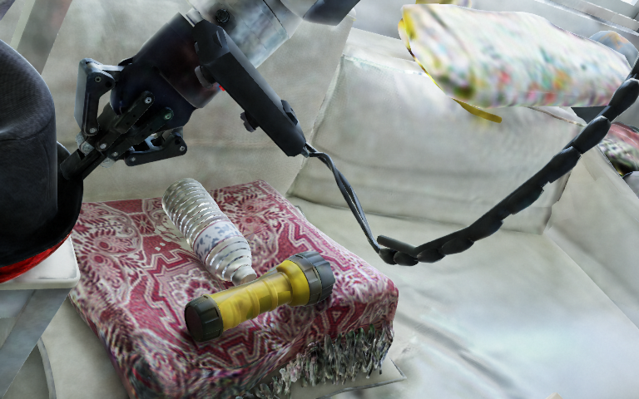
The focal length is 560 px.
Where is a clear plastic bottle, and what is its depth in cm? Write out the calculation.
Pixel: (214, 252)
Opposite edges: (188, 243), (225, 214)
Size in the image = √((225 − 188)² + (243 − 214)²) = 47 px
Real size ≈ 6.7 cm
Depth = focal length × real size ÷ size in the image = 560 × 6.7 ÷ 47 = 79.8 cm
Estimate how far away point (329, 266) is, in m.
0.760
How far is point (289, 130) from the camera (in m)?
0.486
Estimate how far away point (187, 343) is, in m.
0.668
